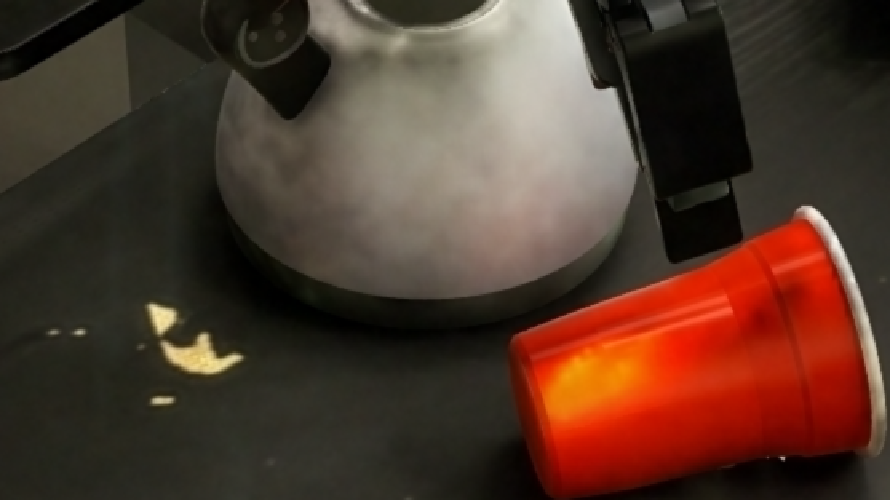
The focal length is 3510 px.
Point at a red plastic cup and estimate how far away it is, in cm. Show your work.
Location: (633, 417)
Endpoints: (517, 412), (868, 324)
Size in the image = √((868 - 517)² + (412 - 324)²) = 362 px
Actual size ≈ 10.9 cm
Distance from the camera = focal length · actual size / size in the image = 3510 · 10.9 / 362 = 105.7 cm
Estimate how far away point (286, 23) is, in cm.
106.7
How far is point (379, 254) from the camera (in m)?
1.092
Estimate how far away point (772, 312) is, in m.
1.030
